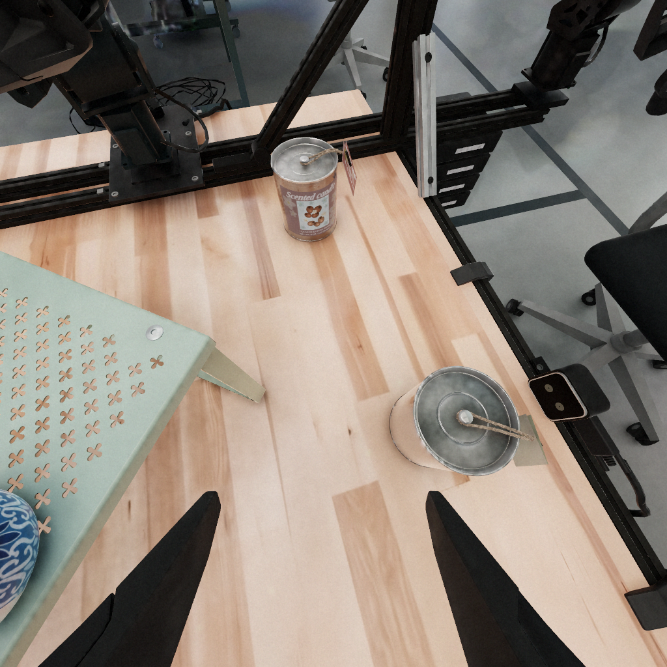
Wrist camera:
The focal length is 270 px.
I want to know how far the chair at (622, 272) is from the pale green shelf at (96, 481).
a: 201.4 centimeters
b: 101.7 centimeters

b

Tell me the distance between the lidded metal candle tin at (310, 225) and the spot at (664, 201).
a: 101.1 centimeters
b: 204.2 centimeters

a

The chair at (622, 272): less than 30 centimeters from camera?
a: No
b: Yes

a

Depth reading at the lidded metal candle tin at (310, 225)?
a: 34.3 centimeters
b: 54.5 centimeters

a

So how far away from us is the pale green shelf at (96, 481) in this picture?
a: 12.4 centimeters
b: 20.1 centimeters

a

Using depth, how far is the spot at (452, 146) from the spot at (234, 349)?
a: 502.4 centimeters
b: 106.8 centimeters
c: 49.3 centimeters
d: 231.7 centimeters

c

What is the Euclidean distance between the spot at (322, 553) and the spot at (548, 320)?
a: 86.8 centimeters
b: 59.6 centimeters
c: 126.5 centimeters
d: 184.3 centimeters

c

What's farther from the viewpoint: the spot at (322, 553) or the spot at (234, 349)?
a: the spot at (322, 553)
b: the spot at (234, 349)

b

